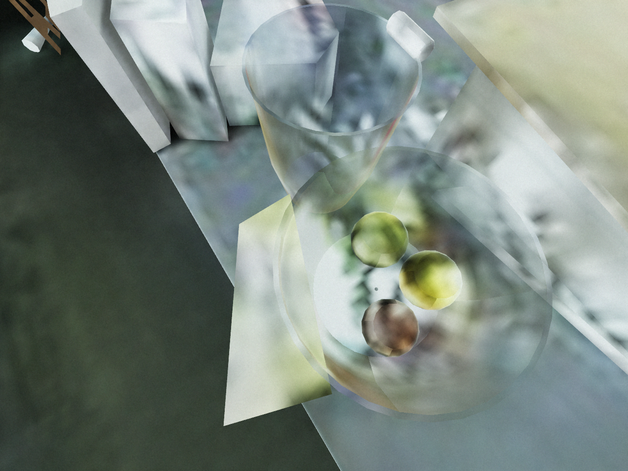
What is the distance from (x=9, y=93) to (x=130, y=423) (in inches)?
20.46

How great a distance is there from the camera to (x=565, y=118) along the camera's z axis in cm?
12.4

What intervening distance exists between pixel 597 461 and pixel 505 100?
23.1 cm

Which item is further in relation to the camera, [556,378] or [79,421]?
[79,421]

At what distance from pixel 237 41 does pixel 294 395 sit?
23.4 centimetres

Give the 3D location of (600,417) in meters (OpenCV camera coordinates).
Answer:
(0.187, 0.119, 0.193)

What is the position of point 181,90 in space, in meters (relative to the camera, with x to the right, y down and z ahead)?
(-0.093, -0.102, 0.207)

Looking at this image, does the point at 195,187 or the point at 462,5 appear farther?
the point at 195,187

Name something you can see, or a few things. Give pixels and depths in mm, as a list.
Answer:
- yellow-green toy lemon [418,273]: 183 mm
- reddish-brown ball [401,333]: 170 mm
- clear jar [328,55]: 183 mm

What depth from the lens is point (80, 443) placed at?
302 millimetres

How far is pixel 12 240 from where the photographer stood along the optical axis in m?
0.37

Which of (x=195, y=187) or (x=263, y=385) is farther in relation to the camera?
(x=195, y=187)

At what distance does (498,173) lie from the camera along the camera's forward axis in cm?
21.0

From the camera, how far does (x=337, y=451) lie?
0.18m

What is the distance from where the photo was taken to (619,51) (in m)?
0.14

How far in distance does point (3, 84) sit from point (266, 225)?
60.0 centimetres

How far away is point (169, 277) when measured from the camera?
36.5 centimetres

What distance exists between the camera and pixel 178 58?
18.4cm
